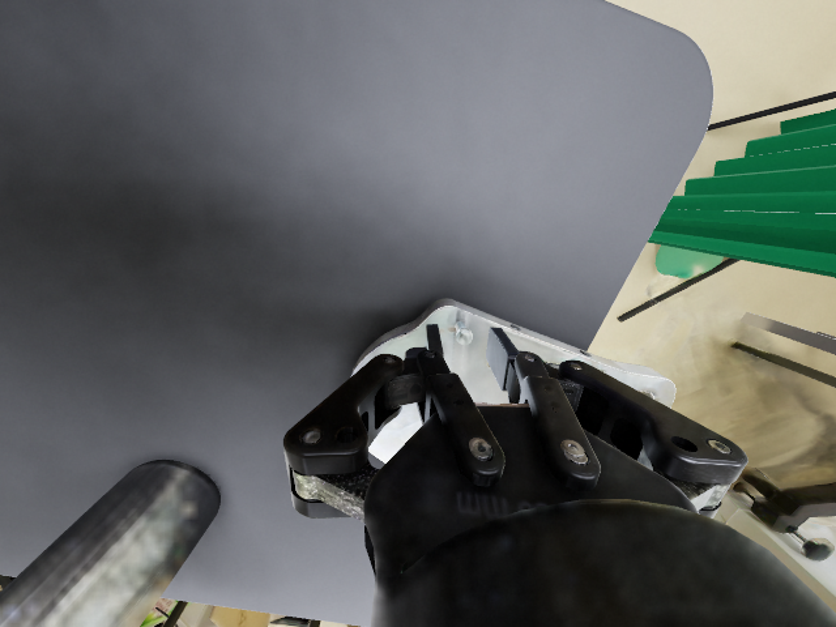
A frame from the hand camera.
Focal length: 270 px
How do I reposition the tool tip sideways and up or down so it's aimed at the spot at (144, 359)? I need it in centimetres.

26.8 centimeters to the left and 4.8 centimeters down

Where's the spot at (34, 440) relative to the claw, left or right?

left

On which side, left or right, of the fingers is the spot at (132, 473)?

left

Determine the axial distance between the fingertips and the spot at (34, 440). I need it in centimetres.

about 5.9 centimeters

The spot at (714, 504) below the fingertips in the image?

yes

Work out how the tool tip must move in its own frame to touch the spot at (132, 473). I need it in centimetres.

30.2 centimeters to the left, 16.1 centimeters down and 4.1 centimeters forward

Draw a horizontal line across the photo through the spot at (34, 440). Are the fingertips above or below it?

above

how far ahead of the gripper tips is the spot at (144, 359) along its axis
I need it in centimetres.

about 5.9 centimeters

